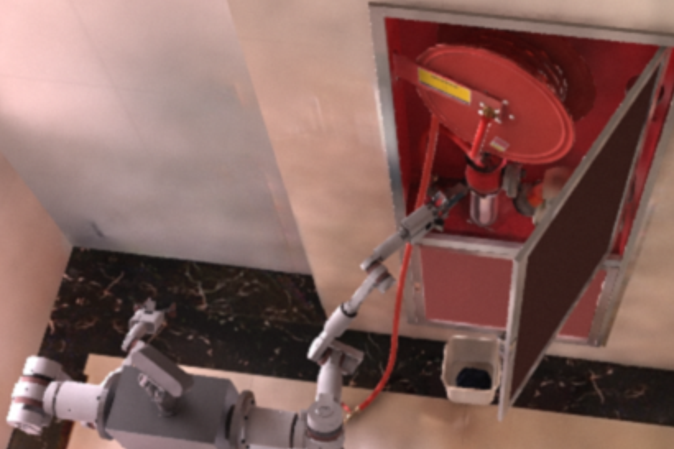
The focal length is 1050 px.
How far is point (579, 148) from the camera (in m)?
3.024
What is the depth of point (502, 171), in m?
2.957
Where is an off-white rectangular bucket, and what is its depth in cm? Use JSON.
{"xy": [485, 357], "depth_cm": 391.4}
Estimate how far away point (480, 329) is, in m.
3.785
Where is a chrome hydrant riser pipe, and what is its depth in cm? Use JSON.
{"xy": [482, 212], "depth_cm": 312.8}
